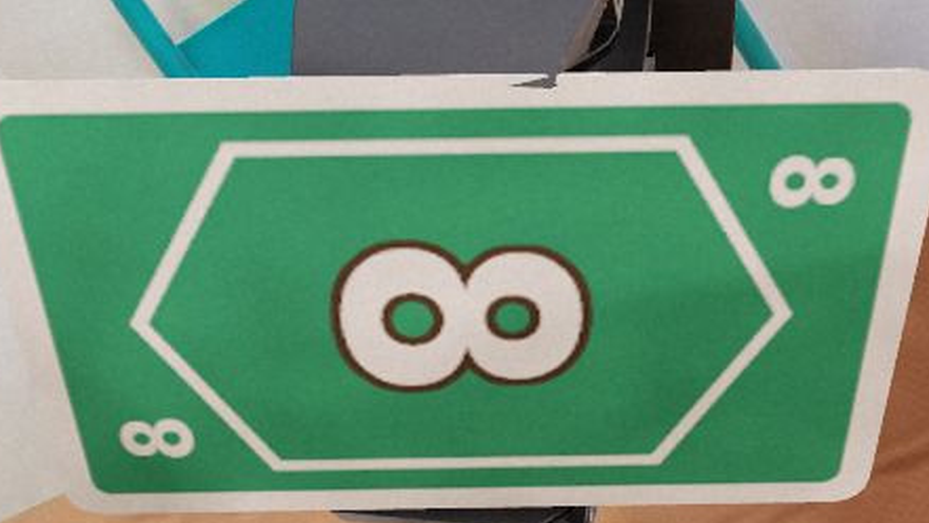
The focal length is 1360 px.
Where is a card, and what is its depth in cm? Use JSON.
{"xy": [696, 308], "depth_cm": 12.7}
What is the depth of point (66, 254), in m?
0.122
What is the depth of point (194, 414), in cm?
13.5
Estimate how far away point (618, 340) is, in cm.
13.0
